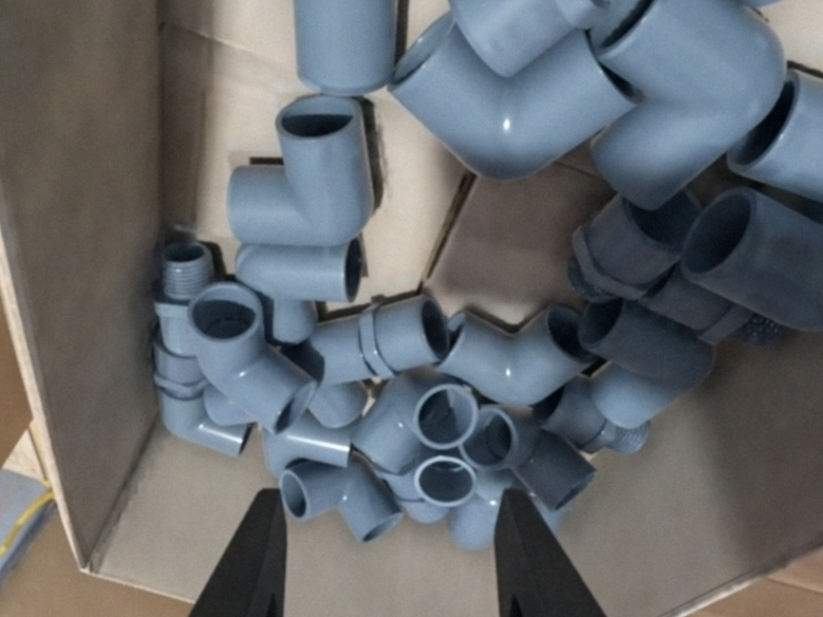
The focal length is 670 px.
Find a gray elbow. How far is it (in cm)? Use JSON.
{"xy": [264, 208], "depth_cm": 21.5}
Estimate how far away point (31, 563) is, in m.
0.701
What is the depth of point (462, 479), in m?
0.289
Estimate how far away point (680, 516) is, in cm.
23.2
